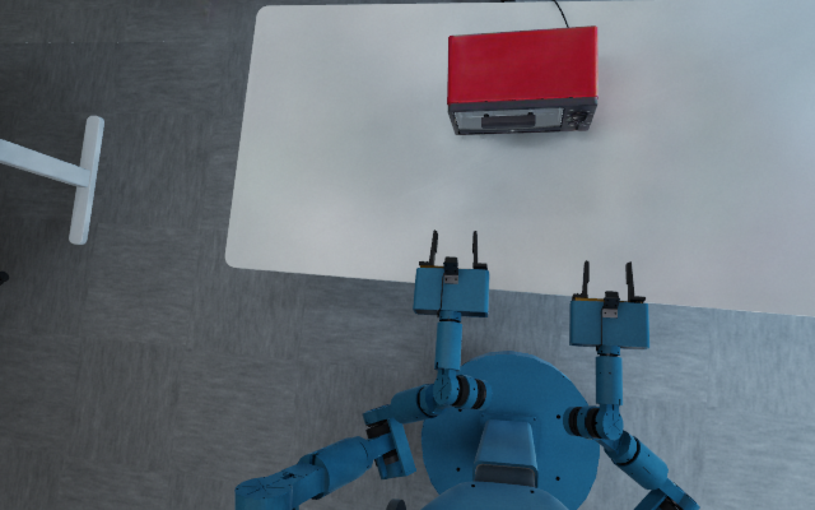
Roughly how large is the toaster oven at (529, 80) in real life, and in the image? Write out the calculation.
Real size ~ 33.1 cm
Edge pixels: (447, 83), (598, 78)
Size in the image = sqrt((598 - 447)**2 + (83 - 78)**2) = 151 px
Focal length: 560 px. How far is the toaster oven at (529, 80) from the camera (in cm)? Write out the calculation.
Distance = focal length * real size / size in the image = 560 * 33.1 / 151 = 122.8 cm
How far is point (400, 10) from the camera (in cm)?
155.2
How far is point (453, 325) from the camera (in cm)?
105.2
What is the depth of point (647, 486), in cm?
111.4
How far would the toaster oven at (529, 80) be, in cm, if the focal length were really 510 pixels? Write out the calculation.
Distance = focal length * real size / size in the image = 510 * 33.1 / 151 = 111.8 cm
